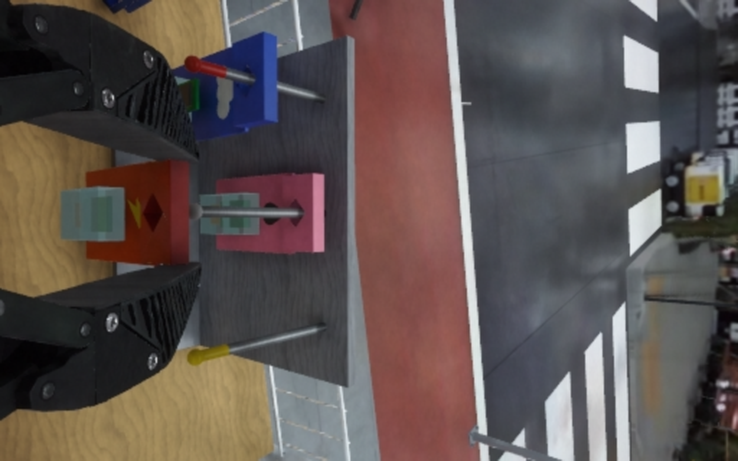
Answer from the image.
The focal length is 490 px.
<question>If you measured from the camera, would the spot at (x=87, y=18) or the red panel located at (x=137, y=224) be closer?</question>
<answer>spot at (x=87, y=18)</answer>
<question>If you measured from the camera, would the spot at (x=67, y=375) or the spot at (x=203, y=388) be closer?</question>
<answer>spot at (x=67, y=375)</answer>
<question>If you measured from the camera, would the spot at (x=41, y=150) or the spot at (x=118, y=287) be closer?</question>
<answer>spot at (x=118, y=287)</answer>
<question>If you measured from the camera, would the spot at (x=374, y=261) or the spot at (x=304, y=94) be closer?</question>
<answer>spot at (x=304, y=94)</answer>
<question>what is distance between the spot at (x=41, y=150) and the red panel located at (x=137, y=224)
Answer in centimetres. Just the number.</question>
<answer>11.4</answer>
